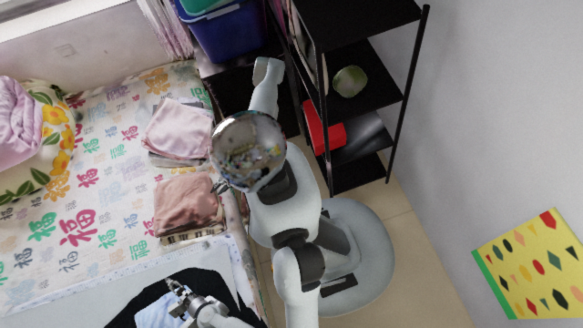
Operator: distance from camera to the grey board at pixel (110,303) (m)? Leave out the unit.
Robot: 1.55
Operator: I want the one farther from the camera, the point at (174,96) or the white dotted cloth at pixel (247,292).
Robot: point at (174,96)
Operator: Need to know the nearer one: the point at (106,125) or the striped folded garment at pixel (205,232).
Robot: striped folded garment at pixel (205,232)
